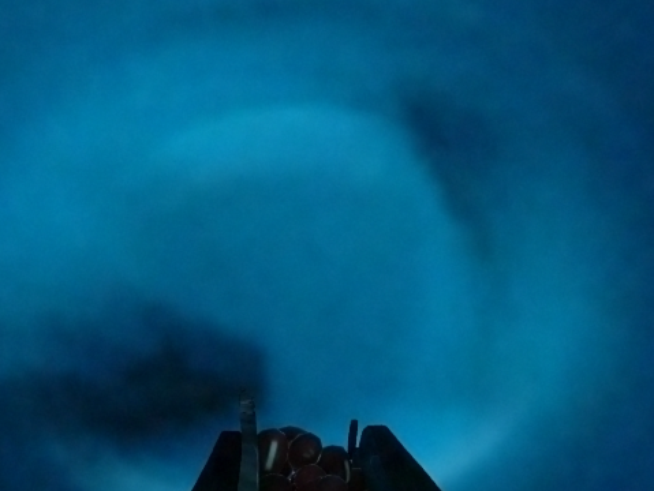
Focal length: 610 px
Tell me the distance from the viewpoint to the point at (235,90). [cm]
9.8 centimeters.
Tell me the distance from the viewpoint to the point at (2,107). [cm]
7.5 centimeters.
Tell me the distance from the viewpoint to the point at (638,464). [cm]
11.4 centimeters.
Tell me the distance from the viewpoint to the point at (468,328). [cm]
13.0 centimeters.
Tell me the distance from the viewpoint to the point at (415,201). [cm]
11.4 centimeters.
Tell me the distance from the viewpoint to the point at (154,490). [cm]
14.1 centimeters.
